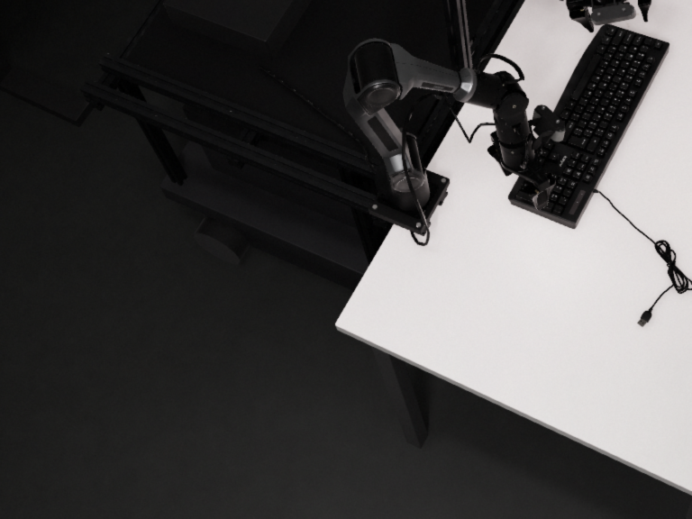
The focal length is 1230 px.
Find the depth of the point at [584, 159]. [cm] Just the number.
232
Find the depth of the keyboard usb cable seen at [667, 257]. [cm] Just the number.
223
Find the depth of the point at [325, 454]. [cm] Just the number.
297
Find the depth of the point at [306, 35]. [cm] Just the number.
259
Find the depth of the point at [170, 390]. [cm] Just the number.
310
